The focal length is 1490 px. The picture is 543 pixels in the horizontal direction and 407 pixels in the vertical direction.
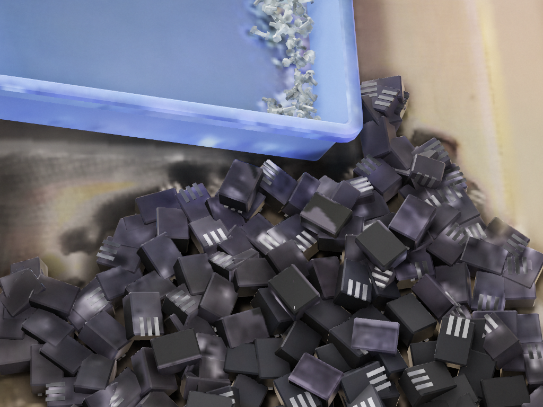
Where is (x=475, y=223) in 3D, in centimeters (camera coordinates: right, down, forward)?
(8.1, 0.8, 58.6)

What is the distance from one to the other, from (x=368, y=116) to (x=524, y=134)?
0.07m

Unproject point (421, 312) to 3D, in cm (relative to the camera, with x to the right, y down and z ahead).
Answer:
(5.7, 4.1, 56.4)

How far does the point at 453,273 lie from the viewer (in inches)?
22.62

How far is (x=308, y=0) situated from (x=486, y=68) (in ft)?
0.27

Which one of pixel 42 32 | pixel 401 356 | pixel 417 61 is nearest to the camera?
pixel 401 356

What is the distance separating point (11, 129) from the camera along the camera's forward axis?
62.5 centimetres

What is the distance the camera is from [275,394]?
566 mm

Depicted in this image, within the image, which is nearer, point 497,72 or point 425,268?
point 425,268

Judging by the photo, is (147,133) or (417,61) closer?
(147,133)

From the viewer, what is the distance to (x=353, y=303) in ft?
1.85

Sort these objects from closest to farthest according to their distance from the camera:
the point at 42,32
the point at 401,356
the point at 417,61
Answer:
1. the point at 401,356
2. the point at 42,32
3. the point at 417,61

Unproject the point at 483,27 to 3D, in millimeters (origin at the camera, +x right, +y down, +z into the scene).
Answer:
(91, -76, 642)

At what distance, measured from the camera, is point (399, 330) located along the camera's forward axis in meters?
0.56

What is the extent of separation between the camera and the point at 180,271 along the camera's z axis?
572 millimetres

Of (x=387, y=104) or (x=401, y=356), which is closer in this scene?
(x=401, y=356)

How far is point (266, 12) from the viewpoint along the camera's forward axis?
0.64 meters

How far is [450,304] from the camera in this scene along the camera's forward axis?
56.4 centimetres

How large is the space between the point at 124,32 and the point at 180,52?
0.080 ft

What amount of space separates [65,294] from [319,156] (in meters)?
0.12

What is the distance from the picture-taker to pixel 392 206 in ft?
1.98

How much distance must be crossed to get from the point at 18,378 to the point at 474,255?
183mm

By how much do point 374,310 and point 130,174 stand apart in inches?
4.75
